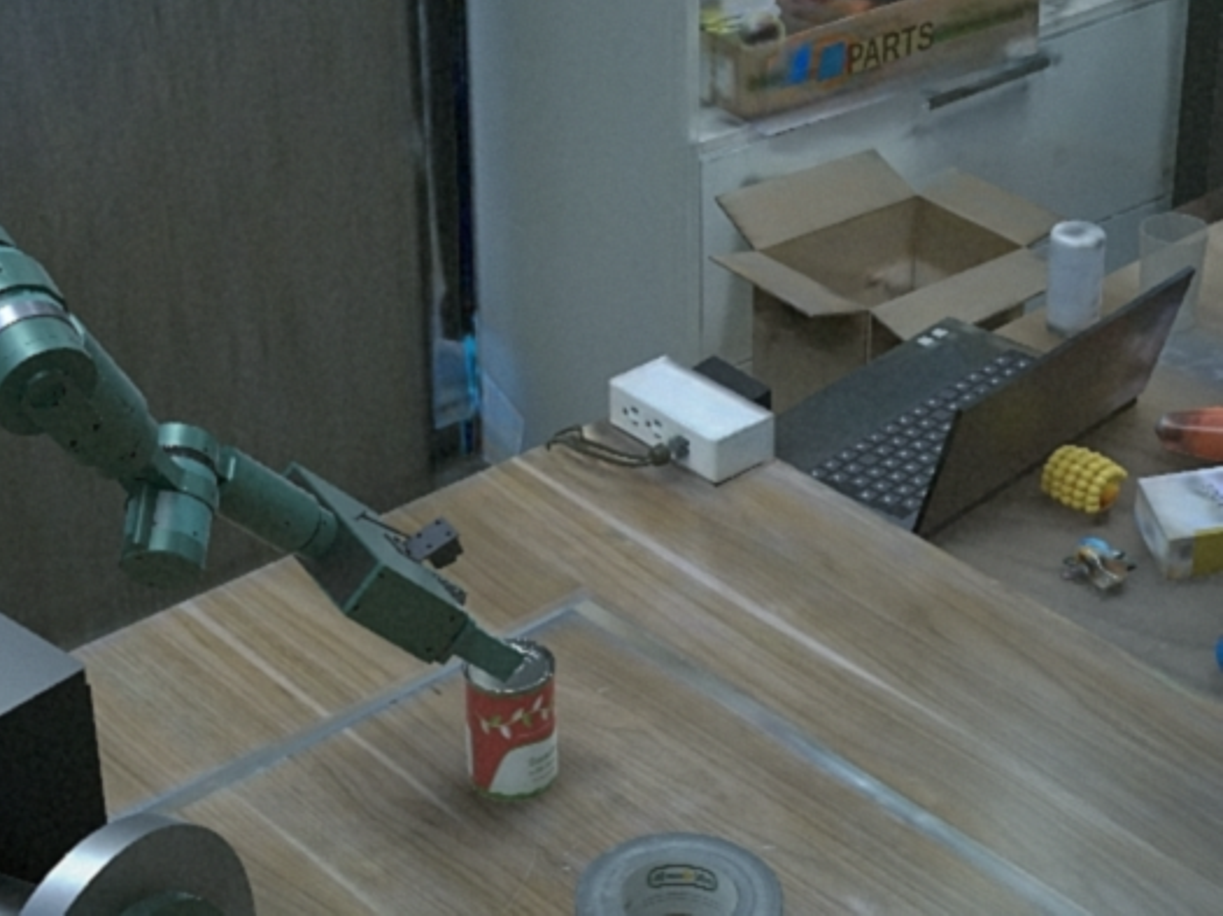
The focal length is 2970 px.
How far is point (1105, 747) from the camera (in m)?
2.198
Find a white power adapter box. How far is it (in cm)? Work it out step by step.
Location: (648, 399)
Edge pixels: (612, 377), (765, 461)
Size in pixels = sqrt((765 - 612)^2 + (461 - 377)^2) = 175 px
Actual size: about 15.7 cm
Distance = focal length * actual size / size in pixels = 2970 * 15.7 / 175 = 266.5 cm
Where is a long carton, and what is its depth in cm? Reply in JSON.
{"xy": [825, 50], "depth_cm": 366.9}
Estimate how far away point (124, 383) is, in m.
1.809
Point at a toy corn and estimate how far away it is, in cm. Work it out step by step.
Location: (1079, 478)
Edge pixels: (1048, 463), (1117, 494)
Size in pixels = sqrt((1117 - 1048)^2 + (494 - 463)^2) = 76 px
Actual size: about 6.7 cm
Distance = focal length * actual size / size in pixels = 2970 * 6.7 / 76 = 261.8 cm
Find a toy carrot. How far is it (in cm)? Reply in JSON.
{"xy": [1198, 430], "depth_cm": 268.0}
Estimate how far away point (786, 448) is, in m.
2.719
